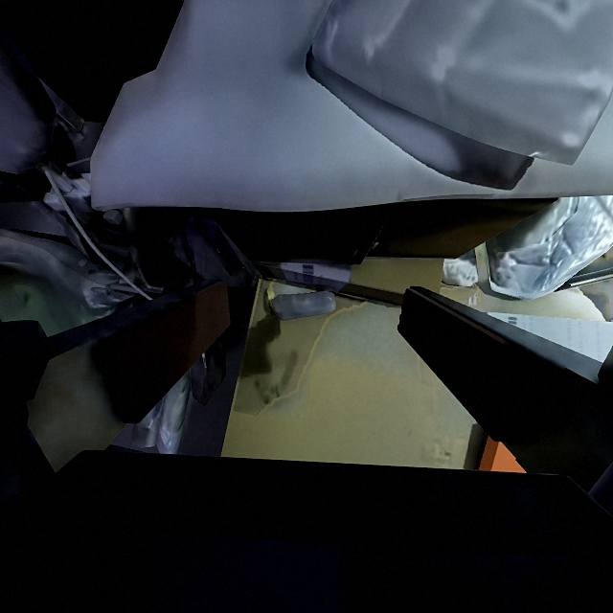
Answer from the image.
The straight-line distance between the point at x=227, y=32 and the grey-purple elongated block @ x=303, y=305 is 17.2 cm.
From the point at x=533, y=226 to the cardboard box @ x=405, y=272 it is 11.2 cm.
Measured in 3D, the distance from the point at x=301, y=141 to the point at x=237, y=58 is 5.9 cm.
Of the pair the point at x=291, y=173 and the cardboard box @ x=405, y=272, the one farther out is the cardboard box @ x=405, y=272.
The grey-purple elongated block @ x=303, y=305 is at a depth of 19.8 cm.
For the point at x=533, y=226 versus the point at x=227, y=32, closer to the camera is the point at x=227, y=32.
